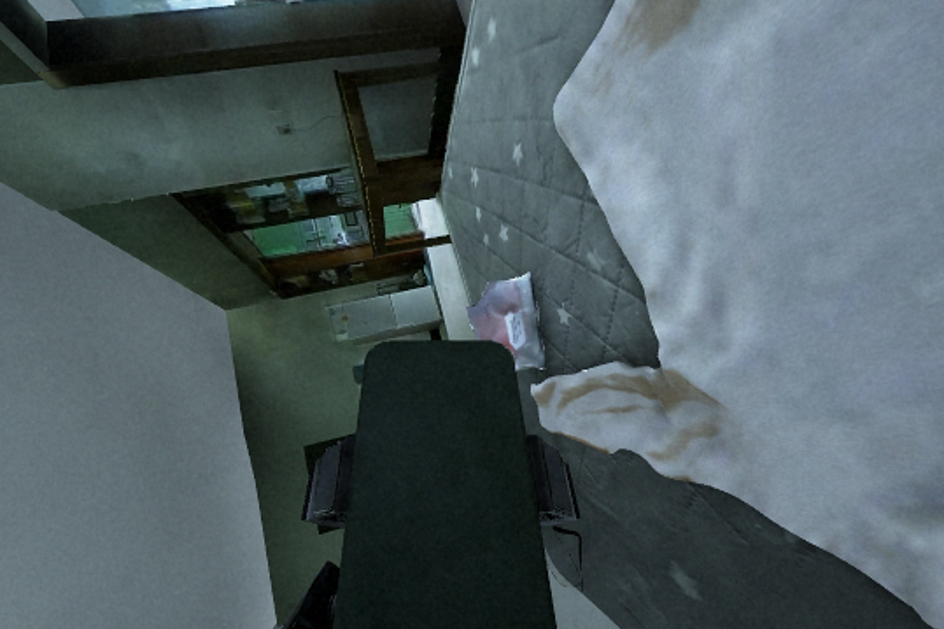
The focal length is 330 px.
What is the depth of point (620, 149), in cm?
20.9
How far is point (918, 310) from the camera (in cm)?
11.2
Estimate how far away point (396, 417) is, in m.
0.13
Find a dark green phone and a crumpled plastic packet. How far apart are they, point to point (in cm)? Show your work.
Dark green phone: pixel (419, 461), depth ≈ 12.4 cm
Crumpled plastic packet: pixel (498, 312), depth ≈ 38.3 cm
Difference in the image plane ≈ 11.7 cm
Depth difference = 38.3 − 12.4 = 25.9 cm
Straight-line distance = √(difference in the image plane² + depth difference²) = √(11.7² + 25.9²) = 28.4 cm
